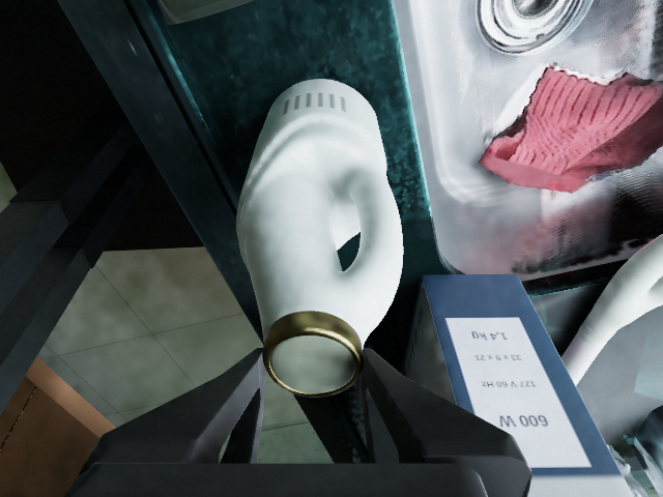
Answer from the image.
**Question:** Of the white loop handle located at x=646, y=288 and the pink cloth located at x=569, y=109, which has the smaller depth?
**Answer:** The closer one is the white loop handle.

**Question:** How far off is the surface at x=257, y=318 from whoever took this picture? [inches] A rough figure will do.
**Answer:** That's 16 inches.

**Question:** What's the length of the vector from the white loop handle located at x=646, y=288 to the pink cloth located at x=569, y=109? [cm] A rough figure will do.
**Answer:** I get 18 centimetres.

